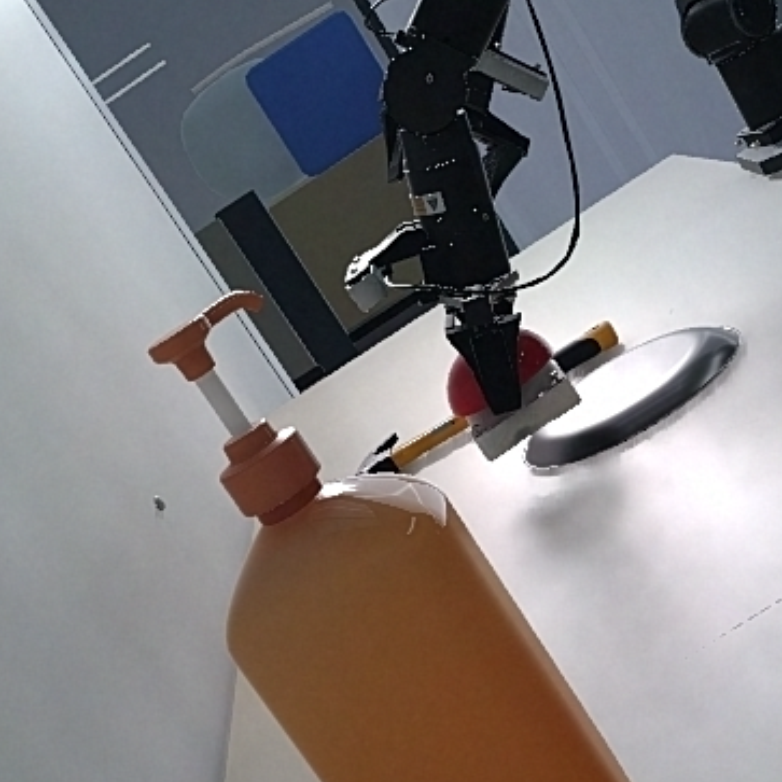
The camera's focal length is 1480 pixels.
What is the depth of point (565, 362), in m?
1.371
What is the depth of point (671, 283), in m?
1.458
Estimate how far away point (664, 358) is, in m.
1.174
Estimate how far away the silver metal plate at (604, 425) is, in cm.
117.1
